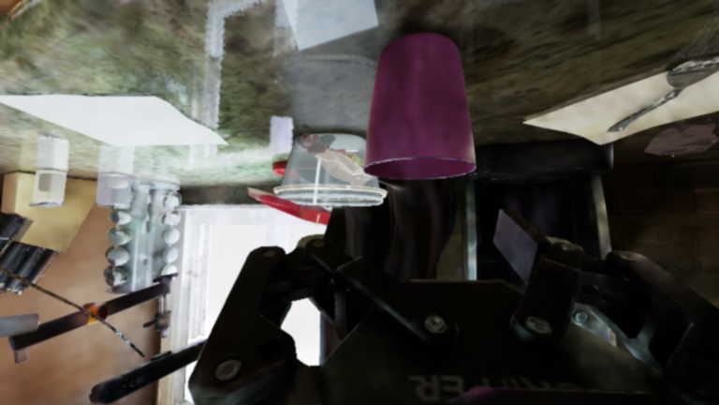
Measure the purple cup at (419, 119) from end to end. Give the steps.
True size ~ 10.5 cm
Edges: (419, 33), (419, 179)
Size in pixels = 179 - 33 = 146 px
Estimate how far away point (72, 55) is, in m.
0.21
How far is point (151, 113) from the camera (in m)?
0.32
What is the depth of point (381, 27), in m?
0.17
